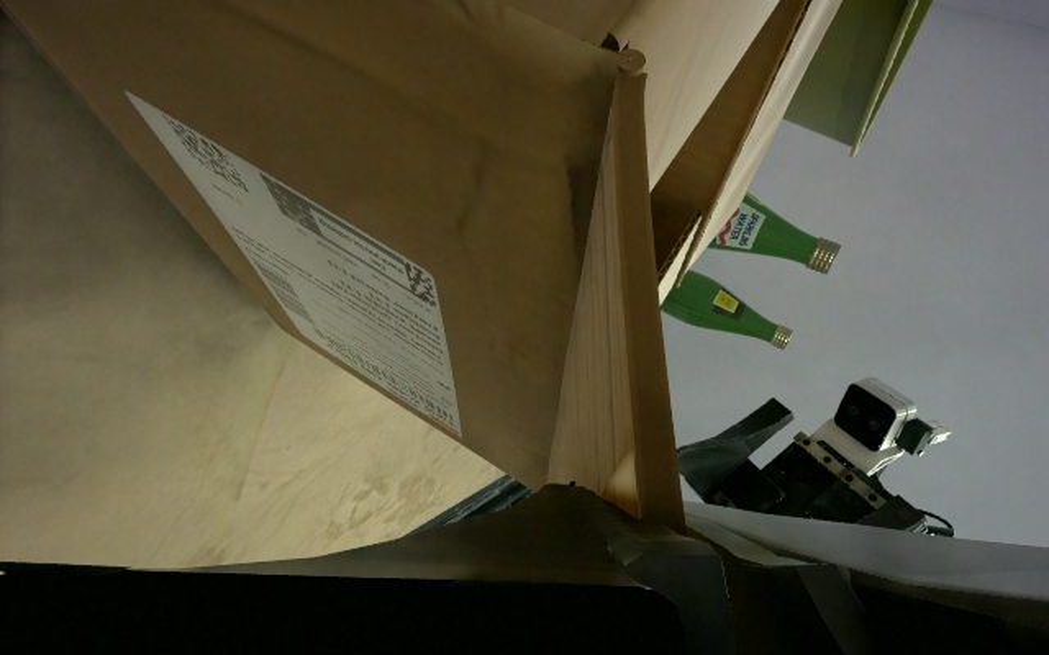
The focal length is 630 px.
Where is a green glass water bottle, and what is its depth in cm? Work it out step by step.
Location: (710, 307)
Opposite edges: (712, 330), (731, 291)
Apparent size = √((731 - 712)² + (330 - 291)²) = 43 px
Physical size ≈ 5.4 cm
Depth = focal length · physical size / apparent size = 630 · 5.4 / 43 = 79.1 cm
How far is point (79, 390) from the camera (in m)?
0.204
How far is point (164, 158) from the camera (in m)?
0.149
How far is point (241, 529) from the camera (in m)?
0.312
